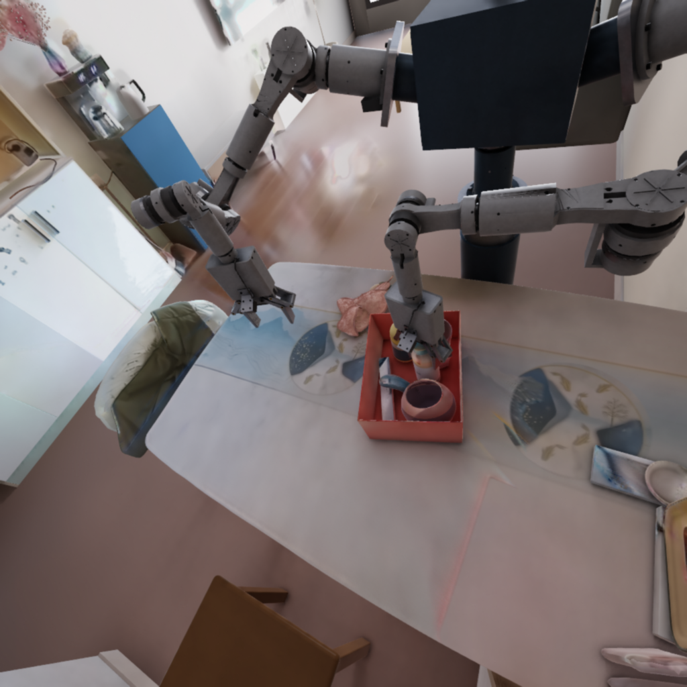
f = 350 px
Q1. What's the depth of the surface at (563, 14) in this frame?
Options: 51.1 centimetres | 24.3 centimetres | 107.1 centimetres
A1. 51.1 centimetres

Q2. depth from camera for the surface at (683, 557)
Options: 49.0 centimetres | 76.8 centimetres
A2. 49.0 centimetres

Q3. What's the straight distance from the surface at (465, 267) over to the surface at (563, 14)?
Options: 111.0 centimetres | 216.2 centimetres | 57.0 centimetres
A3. 57.0 centimetres

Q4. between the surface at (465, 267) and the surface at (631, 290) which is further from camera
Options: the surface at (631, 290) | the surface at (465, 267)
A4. the surface at (631, 290)

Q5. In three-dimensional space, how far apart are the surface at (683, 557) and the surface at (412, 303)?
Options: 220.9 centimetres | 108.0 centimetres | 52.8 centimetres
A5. 52.8 centimetres

